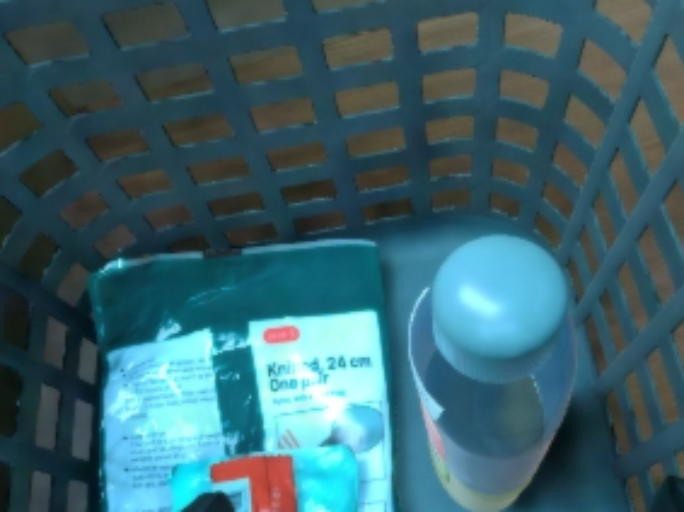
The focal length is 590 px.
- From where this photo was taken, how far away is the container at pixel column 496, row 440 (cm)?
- 14.2 centimeters.
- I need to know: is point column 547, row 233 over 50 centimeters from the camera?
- No.
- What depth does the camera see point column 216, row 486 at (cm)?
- 23.0 centimeters.
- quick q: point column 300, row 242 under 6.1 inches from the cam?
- No.
